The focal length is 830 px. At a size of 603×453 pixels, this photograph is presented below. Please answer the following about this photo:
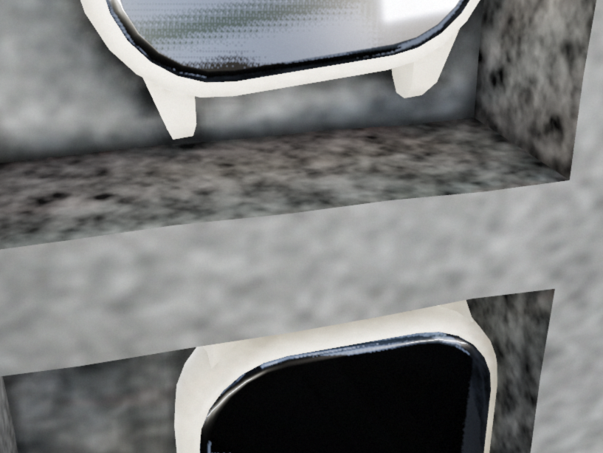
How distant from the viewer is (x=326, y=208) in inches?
2.86

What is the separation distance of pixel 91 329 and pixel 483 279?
0.122 ft

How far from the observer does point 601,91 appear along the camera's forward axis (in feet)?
0.25

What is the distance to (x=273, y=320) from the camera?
0.08 m

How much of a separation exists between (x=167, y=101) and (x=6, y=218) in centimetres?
1.7

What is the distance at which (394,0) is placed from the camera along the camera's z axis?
74 mm

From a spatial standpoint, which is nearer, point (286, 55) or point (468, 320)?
point (286, 55)

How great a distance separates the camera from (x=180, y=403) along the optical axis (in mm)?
90

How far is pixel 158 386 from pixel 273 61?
0.04 meters

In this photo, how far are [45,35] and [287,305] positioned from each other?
0.04 metres

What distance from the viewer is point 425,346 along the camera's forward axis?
0.09m

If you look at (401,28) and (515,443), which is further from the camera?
(515,443)

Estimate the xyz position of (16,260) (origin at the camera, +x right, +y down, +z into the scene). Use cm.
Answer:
(-2.3, 0.3, 6.7)

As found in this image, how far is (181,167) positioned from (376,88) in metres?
0.02

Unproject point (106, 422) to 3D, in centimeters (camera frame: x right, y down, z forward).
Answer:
(-2.3, 2.3, 9.9)

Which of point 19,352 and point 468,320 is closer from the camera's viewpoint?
point 19,352

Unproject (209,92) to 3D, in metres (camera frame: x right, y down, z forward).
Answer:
(-0.008, -0.012, 0.074)

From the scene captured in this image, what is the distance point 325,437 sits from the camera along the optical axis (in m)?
0.09

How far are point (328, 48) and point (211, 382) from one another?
37mm

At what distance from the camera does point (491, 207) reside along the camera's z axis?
7.7 centimetres

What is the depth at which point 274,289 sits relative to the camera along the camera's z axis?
7.5cm
